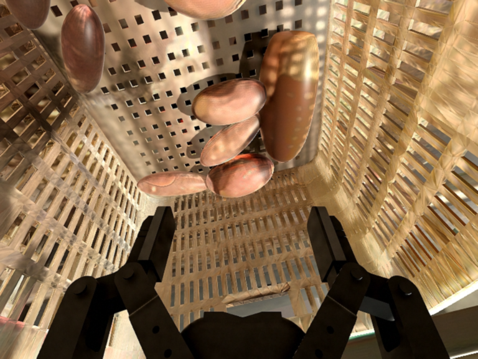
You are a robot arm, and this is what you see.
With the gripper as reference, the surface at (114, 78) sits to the left.
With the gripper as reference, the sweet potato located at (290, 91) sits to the right.
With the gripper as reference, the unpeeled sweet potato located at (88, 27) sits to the left.
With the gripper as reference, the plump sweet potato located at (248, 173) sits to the right.
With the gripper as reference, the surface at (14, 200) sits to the left.
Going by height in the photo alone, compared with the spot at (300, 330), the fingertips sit higher.
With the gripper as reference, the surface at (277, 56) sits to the right.
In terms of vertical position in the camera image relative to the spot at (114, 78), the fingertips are further down.
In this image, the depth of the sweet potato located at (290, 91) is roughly 0.270 m.
